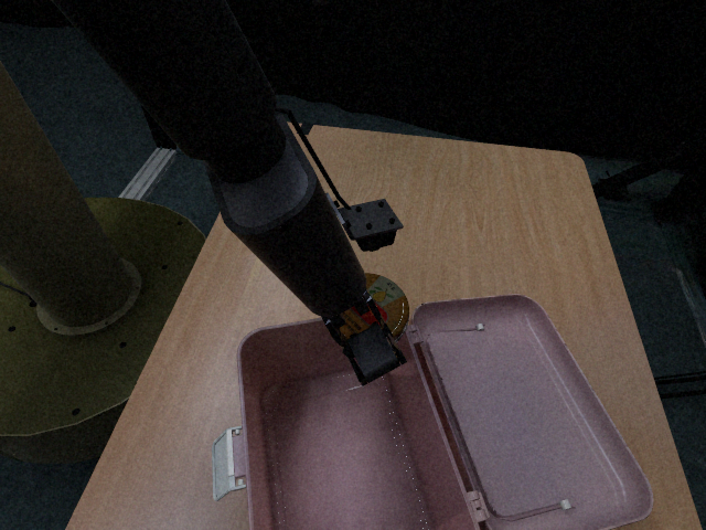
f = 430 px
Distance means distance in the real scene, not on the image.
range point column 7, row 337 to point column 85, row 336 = 14.4 centimetres
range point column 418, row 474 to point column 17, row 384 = 71.9 centimetres
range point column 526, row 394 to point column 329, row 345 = 19.6 centimetres
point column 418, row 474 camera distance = 42.9 centimetres
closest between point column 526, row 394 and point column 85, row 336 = Point column 526, row 394
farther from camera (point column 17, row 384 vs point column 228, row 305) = Point column 17, row 384
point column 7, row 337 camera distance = 80.0 centimetres
